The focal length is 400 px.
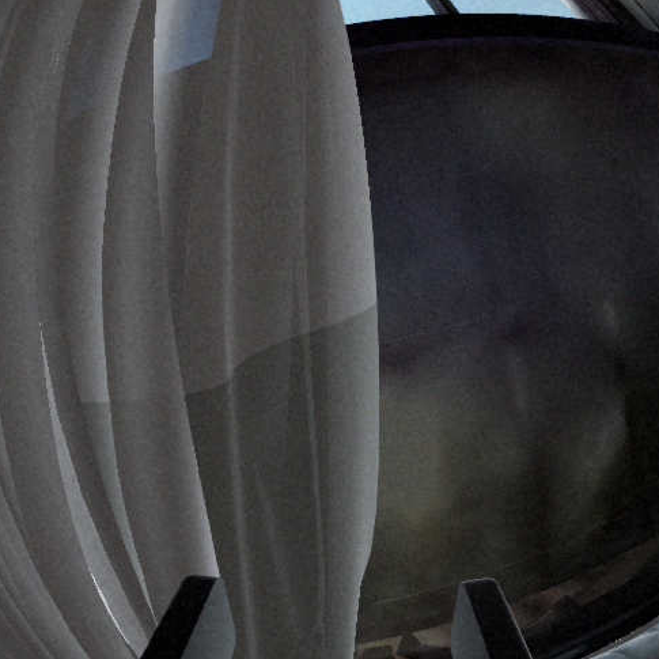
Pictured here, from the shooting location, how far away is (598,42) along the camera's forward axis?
1.401ft

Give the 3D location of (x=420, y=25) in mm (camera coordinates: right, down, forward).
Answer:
(120, -430, 447)

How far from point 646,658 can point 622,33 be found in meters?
0.868

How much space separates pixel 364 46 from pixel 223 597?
1.887ft

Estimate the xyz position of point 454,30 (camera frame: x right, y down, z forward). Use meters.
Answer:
(0.167, -0.423, 0.442)

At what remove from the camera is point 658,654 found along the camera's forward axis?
186 millimetres

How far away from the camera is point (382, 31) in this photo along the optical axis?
44.9 centimetres

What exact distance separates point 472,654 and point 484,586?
0.044 feet

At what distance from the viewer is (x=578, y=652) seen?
29.7 centimetres

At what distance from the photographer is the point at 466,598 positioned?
0.059 metres

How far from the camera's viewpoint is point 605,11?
0.541 metres

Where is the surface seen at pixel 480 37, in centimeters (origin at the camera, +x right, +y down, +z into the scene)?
(20.3, -41.3, 43.7)

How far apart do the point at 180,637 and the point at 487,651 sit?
4.9cm

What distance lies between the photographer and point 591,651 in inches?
11.64

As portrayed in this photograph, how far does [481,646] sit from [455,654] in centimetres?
2.1

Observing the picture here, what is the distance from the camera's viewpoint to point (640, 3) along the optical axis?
45.9cm

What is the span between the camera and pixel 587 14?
0.609m

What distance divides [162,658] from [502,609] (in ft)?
0.185
